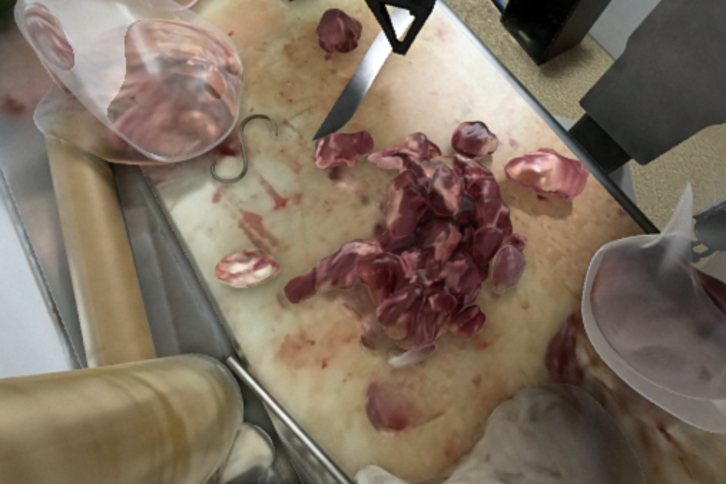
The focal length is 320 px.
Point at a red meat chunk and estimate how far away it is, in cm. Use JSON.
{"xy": [567, 173], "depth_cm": 39.3}
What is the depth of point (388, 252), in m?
0.36
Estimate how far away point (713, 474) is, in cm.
33.2
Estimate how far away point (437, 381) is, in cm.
33.6
